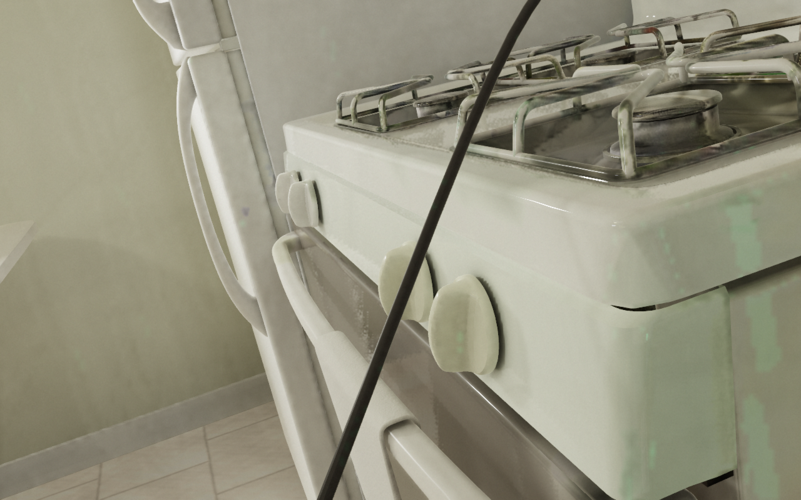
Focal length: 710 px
length of the stove knob near [471, 336] ... 0.051 metres
the stove grate near [590, 78] camera range ... 0.467 metres
